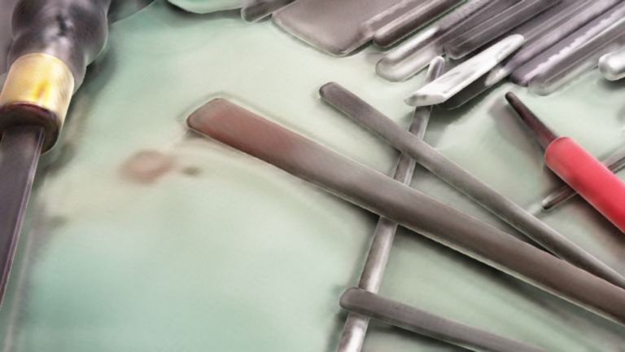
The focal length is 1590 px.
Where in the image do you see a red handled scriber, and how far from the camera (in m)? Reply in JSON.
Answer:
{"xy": [601, 195], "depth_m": 0.354}

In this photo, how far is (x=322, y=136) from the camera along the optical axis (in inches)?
15.35

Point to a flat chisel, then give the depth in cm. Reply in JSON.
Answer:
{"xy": [296, 158], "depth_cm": 38.0}

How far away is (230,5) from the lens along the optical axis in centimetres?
43.9

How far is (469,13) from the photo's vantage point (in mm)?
422

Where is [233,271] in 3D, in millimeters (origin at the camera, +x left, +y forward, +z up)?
(18, 355, -21)

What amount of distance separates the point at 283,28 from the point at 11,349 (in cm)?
13.2

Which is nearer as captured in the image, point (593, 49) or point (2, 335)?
point (2, 335)

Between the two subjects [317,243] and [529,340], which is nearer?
[529,340]

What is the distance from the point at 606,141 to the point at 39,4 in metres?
0.150

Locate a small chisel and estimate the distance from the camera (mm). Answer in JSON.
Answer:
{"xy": [458, 331], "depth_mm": 329}

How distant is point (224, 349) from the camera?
0.335 metres

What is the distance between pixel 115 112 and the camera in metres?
0.413

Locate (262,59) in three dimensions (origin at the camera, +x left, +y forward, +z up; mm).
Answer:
(13, 421, 31)

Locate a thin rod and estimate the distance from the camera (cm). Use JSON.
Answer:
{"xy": [446, 169], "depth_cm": 37.1}

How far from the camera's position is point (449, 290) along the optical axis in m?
0.345

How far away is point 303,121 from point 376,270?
0.061 meters

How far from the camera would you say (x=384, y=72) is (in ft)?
1.337

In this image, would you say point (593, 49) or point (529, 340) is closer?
point (529, 340)

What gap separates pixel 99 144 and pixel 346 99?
64 millimetres

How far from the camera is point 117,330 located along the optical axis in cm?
34.3
